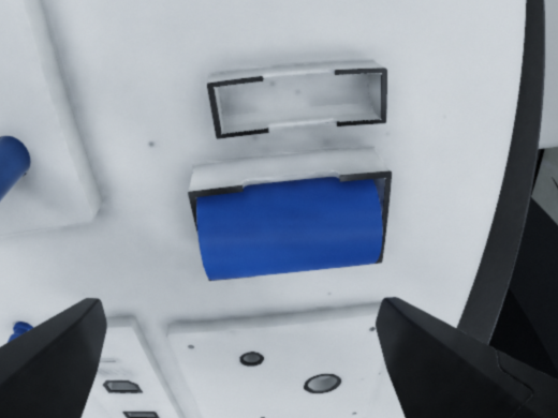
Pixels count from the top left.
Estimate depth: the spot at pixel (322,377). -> 21.7 cm
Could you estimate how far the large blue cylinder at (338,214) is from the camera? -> 12.0 cm
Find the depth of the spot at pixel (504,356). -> 6.4 cm
